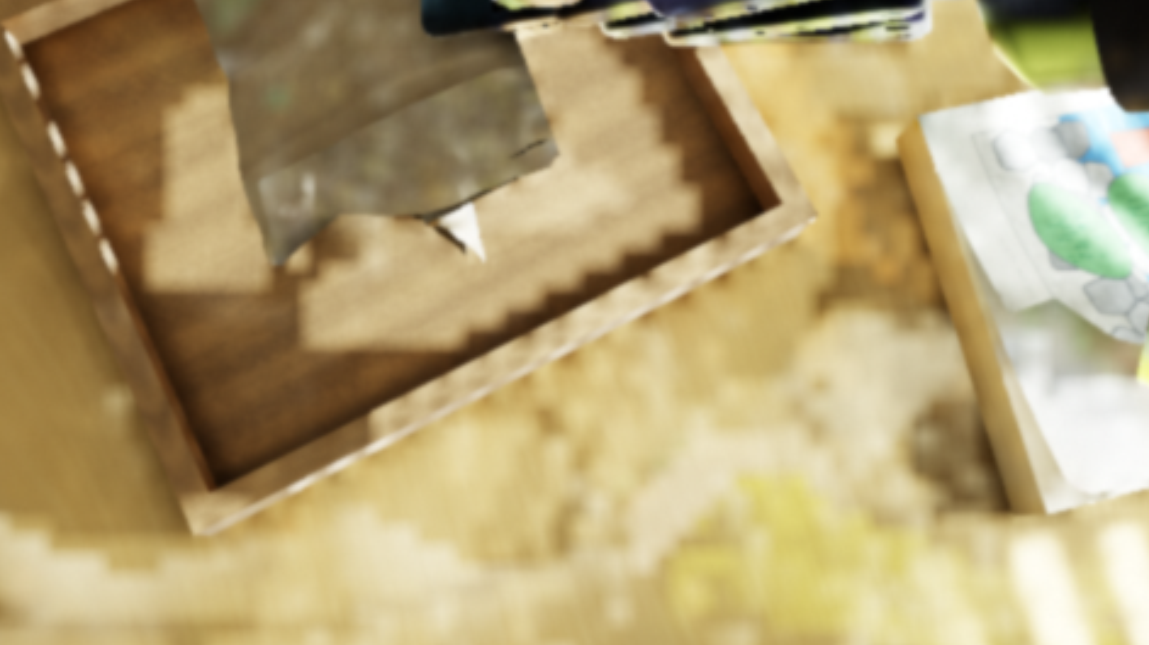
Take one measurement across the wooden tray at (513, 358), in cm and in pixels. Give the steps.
Physical span ~ 19.9 cm
Edges: (190, 525), (812, 206)
Span in the image = sqrt((812 - 190)**2 + (525 - 206)**2) = 699 px
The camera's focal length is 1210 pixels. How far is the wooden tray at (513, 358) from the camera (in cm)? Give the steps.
Distance from the camera = focal length * physical span / span in the image = 1210 * 19.9 / 699 = 34.4 cm
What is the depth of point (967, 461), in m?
0.372
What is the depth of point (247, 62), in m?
0.304
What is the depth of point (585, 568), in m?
0.355
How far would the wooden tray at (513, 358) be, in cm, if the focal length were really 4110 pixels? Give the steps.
Distance from the camera = focal length * physical span / span in the image = 4110 * 19.9 / 699 = 117.0 cm
